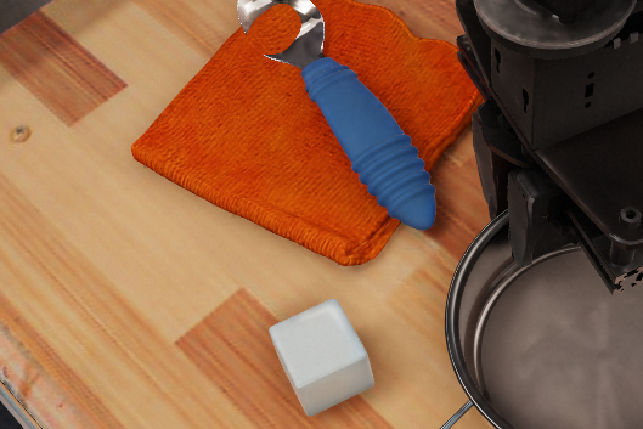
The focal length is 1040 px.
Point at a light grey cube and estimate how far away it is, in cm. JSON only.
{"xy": [320, 339], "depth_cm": 32.7}
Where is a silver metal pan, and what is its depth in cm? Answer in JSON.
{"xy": [588, 360], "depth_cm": 33.2}
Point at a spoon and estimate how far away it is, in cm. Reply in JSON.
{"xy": [357, 108], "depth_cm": 37.9}
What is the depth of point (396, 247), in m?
0.371
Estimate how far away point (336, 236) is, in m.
0.362
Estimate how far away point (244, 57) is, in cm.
41.5
